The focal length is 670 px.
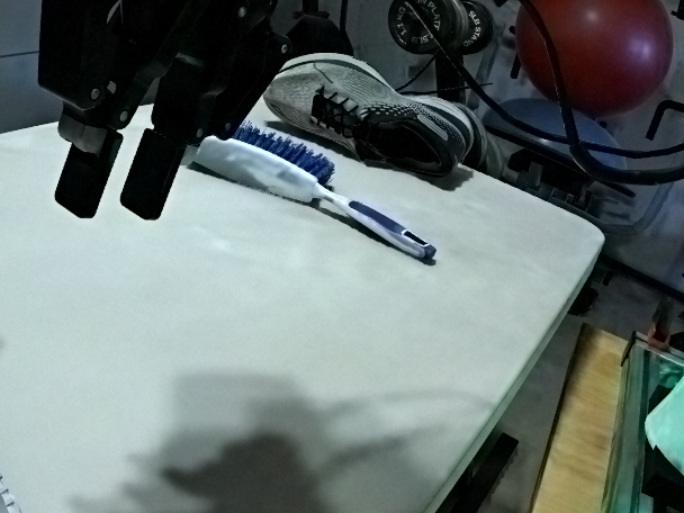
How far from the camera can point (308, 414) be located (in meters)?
0.409

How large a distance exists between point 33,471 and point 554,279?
1.794ft

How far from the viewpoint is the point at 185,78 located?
27.9 cm

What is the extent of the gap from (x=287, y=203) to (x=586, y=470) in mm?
416

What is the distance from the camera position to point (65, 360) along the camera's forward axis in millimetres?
394

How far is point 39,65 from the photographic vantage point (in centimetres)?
22.6

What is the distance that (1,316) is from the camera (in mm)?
414

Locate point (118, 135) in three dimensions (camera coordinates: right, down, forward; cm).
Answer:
(-8.7, -4.8, 25.1)

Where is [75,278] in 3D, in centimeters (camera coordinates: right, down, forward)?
(-20.0, 1.5, 47.7)

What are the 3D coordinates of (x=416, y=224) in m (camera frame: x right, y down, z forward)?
(0.081, -0.035, 0.725)

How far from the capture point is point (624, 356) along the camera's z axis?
0.831 metres

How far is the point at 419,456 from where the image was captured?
398 mm

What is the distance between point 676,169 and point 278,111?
630mm

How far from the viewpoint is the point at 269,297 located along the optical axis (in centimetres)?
52.0

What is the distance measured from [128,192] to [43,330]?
173 mm

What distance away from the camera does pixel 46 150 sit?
677mm

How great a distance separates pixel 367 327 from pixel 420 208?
287mm
